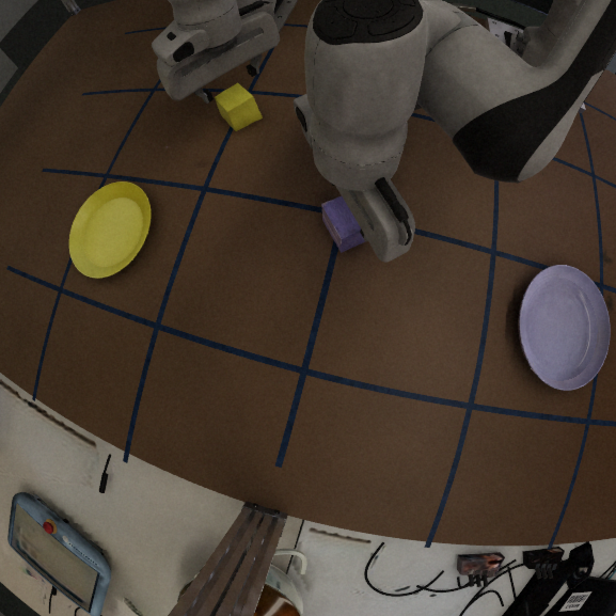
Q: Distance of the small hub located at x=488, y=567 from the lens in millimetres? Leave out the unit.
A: 448
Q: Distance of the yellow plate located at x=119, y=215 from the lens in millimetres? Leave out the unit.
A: 555
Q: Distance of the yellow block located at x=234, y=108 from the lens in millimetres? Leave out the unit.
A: 516
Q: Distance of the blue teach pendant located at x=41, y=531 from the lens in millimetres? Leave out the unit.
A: 487
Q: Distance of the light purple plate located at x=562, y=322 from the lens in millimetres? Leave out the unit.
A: 471
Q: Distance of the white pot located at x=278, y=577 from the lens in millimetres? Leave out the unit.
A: 455
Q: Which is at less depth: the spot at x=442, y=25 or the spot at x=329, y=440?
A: spot at x=442, y=25
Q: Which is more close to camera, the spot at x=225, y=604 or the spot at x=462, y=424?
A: spot at x=225, y=604
